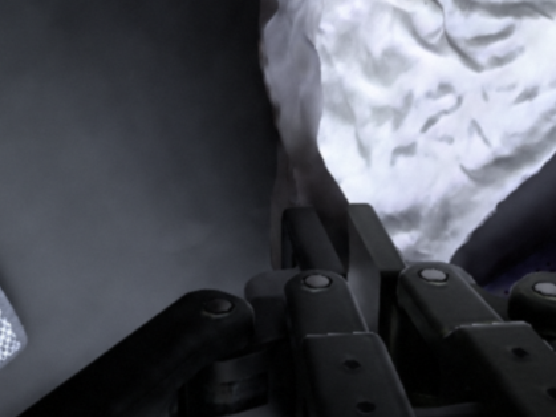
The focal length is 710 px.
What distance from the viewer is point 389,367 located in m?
0.097

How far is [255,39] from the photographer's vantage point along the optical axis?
302mm

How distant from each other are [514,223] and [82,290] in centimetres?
27.6

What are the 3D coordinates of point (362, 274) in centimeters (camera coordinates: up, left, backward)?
(-1.4, -1.8, -15.1)

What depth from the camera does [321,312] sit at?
117mm

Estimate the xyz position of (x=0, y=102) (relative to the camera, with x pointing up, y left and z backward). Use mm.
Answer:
(39, 104, -257)

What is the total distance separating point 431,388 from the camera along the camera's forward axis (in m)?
0.131

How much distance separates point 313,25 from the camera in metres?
0.192

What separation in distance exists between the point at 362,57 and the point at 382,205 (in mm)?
89

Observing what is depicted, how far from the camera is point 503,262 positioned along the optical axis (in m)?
0.470

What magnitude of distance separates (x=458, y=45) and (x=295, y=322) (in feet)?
0.912

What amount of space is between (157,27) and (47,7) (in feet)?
0.146

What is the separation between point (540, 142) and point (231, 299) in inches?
13.46

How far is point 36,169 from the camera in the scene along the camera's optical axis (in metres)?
0.277

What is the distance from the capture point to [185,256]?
33.5 cm

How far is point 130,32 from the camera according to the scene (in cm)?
27.1

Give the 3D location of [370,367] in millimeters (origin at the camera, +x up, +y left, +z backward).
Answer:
(-21, -12, -97)
